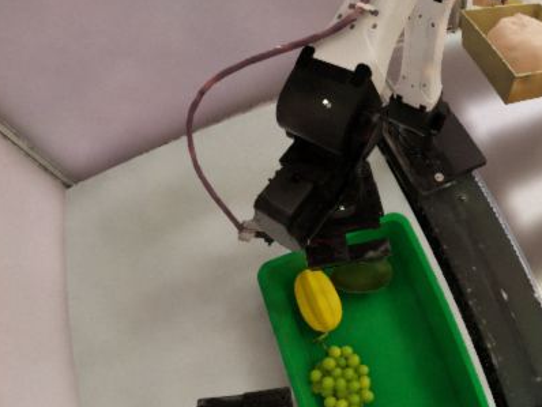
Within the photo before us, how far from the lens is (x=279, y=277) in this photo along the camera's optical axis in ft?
2.004

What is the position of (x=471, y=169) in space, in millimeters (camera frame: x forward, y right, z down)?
(632, 366, -67)

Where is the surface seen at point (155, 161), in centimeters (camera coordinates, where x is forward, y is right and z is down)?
(84.2, -26.1, -9.8)

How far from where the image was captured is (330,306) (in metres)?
0.554

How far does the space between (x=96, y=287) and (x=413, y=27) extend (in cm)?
73.9

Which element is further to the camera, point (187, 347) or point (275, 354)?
point (187, 347)

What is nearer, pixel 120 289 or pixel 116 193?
pixel 120 289

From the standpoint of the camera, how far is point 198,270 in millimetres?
691

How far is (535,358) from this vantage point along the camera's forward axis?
0.467 meters

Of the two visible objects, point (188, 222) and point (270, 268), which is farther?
point (188, 222)

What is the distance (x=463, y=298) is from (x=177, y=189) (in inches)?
23.28

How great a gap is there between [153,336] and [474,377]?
1.788 feet

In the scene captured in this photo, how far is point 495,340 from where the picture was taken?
50.0cm

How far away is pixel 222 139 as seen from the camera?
0.819 m

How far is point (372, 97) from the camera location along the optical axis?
0.303 metres

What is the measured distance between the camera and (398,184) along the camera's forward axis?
67.5cm

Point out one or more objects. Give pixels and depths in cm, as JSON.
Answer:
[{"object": "open box", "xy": [482, 51], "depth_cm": 68.6}, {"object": "yellow fruit", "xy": [322, 296], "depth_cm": 55.9}, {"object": "green grapes", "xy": [342, 377], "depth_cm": 51.4}]

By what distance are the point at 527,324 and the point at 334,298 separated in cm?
32.7
